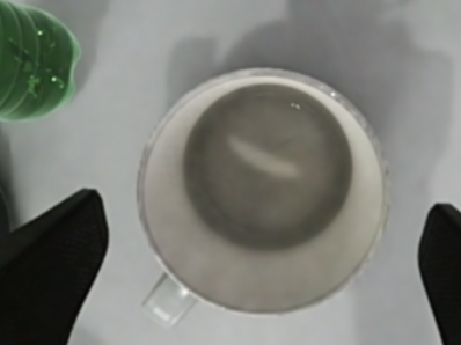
<question>Estimate the white mug seen at column 263, row 213's real width, not how big it looks in the image.
(A) 8.2cm
(B) 17.7cm</question>
<answer>(A) 8.2cm</answer>
<question>What is the distance between the camera and the white mug seen at column 263, row 213?
(A) 12.5cm
(B) 21.0cm
(C) 35.4cm
(D) 7.4cm</question>
<answer>(B) 21.0cm</answer>
